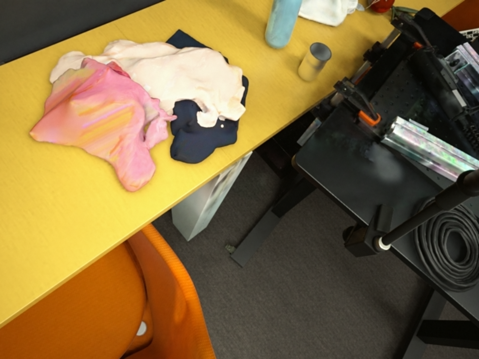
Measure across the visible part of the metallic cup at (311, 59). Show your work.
True size ≈ 5.4 cm
Edges: (305, 56), (323, 67)
Apparent size = √((323 − 305)² + (67 − 56)²) = 21 px
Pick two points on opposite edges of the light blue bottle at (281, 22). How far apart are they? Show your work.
True size ≈ 6.6 cm
Edges: (268, 19), (294, 25)
Apparent size = √((294 − 268)² + (25 − 19)²) = 27 px
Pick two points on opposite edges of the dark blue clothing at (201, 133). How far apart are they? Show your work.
True size ≈ 14.8 cm
Edges: (170, 128), (237, 139)
Apparent size = √((237 − 170)² + (139 − 128)²) = 68 px
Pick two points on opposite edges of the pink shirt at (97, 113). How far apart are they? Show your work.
True size ≈ 23.6 cm
Edges: (51, 88), (155, 145)
Apparent size = √((155 − 51)² + (145 − 88)²) = 119 px
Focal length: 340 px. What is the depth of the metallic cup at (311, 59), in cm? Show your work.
Distance = focal length × true size / apparent size = 340 × 5.4 / 21 = 87.4 cm
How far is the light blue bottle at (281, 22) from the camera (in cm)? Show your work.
Distance = focal length × true size / apparent size = 340 × 6.6 / 27 = 83.1 cm
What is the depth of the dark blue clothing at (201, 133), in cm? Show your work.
Distance = focal length × true size / apparent size = 340 × 14.8 / 68 = 74.0 cm
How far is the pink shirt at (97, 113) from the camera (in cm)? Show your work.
Distance = focal length × true size / apparent size = 340 × 23.6 / 119 = 67.4 cm
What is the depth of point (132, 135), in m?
0.664
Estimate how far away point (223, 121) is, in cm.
76.5
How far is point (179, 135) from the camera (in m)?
0.716
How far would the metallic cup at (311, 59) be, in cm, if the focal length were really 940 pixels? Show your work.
Distance = focal length × true size / apparent size = 940 × 5.4 / 21 = 241.7 cm
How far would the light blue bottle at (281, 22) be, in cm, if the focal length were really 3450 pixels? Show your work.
Distance = focal length × true size / apparent size = 3450 × 6.6 / 27 = 843.3 cm
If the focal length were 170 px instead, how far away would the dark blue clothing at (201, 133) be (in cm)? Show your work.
Distance = focal length × true size / apparent size = 170 × 14.8 / 68 = 37.0 cm
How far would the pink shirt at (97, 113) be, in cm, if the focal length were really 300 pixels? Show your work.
Distance = focal length × true size / apparent size = 300 × 23.6 / 119 = 59.5 cm
